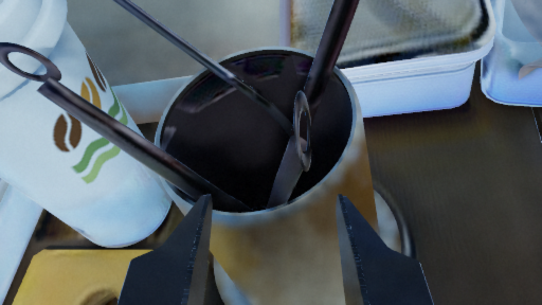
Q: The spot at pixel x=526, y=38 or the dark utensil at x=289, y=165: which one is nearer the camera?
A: The dark utensil at x=289, y=165.
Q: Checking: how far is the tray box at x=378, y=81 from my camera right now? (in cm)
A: Around 34.7 centimetres.
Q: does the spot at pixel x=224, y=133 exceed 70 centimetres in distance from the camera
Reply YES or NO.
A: NO.
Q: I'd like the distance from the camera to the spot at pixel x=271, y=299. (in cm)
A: Around 28.6 centimetres.
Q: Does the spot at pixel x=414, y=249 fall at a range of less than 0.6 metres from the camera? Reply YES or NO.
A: YES.
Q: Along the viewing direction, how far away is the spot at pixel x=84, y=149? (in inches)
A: Around 11.4 inches.
